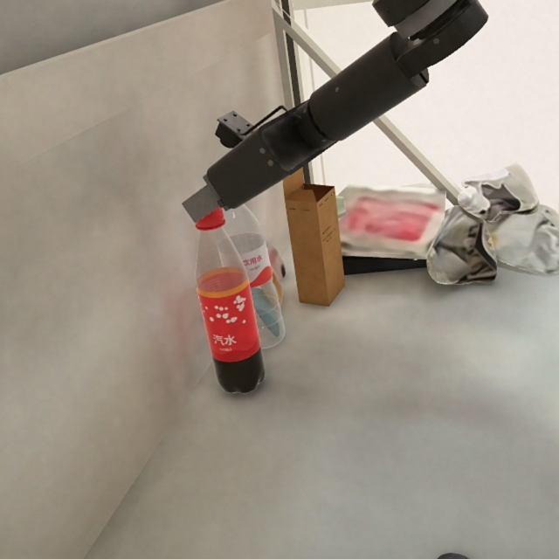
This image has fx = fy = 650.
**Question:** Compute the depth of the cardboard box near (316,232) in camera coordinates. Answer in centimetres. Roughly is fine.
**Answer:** 87

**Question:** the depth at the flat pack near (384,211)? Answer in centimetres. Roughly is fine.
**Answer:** 104

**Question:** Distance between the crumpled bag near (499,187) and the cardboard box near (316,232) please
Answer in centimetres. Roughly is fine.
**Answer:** 35

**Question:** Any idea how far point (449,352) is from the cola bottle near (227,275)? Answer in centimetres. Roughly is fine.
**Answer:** 29

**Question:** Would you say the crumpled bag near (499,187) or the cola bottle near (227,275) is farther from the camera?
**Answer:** crumpled bag

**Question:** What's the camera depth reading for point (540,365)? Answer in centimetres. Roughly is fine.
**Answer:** 74

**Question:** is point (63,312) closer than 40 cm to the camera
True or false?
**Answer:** false

